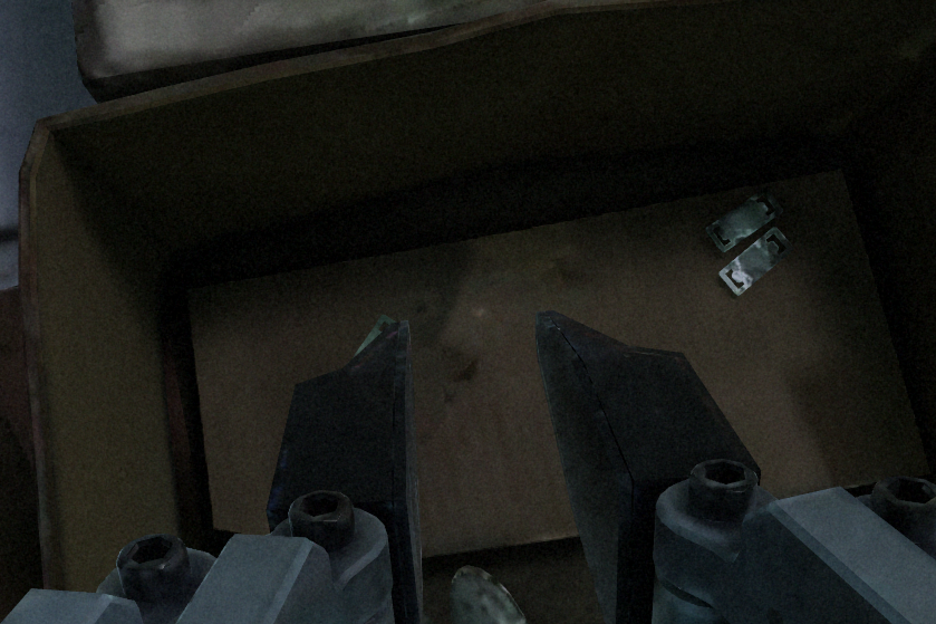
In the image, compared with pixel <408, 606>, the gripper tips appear higher.
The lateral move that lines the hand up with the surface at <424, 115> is 4 mm left.
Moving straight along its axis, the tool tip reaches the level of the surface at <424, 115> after 164 mm.
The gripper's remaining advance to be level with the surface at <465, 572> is 142 mm.
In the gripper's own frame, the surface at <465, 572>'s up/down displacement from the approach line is 153 mm down.
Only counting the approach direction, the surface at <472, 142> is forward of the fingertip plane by 195 mm.
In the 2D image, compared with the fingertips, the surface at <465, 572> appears lower.
